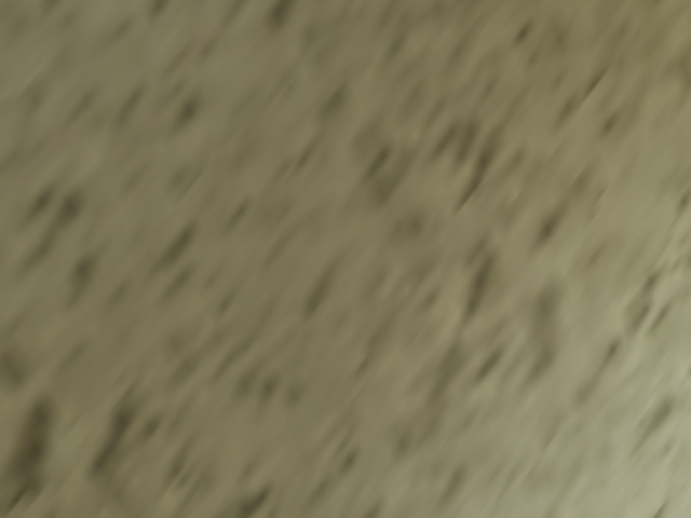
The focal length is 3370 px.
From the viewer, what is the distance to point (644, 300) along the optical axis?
19.75 inches

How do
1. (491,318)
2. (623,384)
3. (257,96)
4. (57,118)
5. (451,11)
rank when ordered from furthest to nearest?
(623,384) > (491,318) > (451,11) > (257,96) > (57,118)

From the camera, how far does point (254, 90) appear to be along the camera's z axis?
40.9 centimetres

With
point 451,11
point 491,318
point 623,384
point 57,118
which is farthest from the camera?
point 623,384

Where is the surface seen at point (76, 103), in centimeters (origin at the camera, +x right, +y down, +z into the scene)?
(-3.1, -1.8, 38.3)

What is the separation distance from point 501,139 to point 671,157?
0.151 feet

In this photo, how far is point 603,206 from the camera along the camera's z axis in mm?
483

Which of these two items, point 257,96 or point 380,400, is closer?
point 257,96

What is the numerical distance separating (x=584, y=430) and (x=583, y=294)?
25mm

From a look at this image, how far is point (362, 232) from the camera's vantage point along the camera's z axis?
0.437 m

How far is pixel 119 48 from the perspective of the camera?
0.386 meters

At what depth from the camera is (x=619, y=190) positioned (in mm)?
485

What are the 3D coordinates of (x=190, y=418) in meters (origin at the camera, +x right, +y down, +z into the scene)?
(-0.019, 0.020, 0.421)

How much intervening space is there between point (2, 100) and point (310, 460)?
0.091m

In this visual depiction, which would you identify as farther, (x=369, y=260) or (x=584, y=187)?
(x=584, y=187)

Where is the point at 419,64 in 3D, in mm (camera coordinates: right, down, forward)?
(10, -25, 434)

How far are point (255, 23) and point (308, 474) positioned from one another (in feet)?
0.233

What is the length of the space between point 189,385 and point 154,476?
12 mm

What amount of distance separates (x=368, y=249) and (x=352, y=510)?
4.0 centimetres

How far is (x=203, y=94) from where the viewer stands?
1.315 feet

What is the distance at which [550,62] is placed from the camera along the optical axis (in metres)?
0.459

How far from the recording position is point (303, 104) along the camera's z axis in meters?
0.417

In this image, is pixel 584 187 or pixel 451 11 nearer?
pixel 451 11
